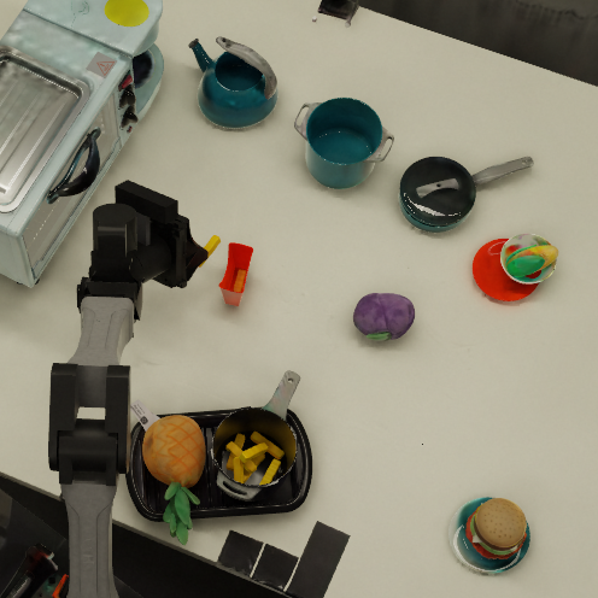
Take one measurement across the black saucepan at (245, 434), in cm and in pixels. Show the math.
Physical size: about 11.1 cm
Endpoints: (213, 434), (296, 436)
Apparent size = sqrt((296 - 213)^2 + (436 - 434)^2) = 83 px
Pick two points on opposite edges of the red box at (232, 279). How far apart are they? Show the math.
Physical size: about 9.0 cm
Endpoints: (227, 303), (242, 243)
Apparent size = sqrt((242 - 227)^2 + (303 - 243)^2) = 62 px
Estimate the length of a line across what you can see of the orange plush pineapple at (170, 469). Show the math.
Physical size: about 7.4 cm
Endpoints: (152, 474), (204, 460)
Apparent size = sqrt((204 - 152)^2 + (474 - 460)^2) = 54 px
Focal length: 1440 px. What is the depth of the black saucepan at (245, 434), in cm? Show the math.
Distance from the camera = focal length * physical size / apparent size = 1440 * 11.1 / 83 = 192.6 cm
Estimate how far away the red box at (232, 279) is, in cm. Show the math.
Distance from the camera = focal length * physical size / apparent size = 1440 * 9.0 / 62 = 209.0 cm
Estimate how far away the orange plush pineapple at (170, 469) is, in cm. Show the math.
Distance from the camera = focal length * physical size / apparent size = 1440 * 7.4 / 54 = 197.3 cm
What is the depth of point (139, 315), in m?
1.847
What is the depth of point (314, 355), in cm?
206.4
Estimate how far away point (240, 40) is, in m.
2.265
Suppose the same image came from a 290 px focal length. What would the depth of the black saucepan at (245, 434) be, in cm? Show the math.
Distance from the camera = focal length * physical size / apparent size = 290 * 11.1 / 83 = 38.8 cm
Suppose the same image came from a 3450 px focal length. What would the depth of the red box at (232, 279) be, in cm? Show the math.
Distance from the camera = focal length * physical size / apparent size = 3450 * 9.0 / 62 = 500.8 cm
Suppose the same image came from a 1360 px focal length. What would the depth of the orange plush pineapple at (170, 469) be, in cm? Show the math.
Distance from the camera = focal length * physical size / apparent size = 1360 * 7.4 / 54 = 186.4 cm
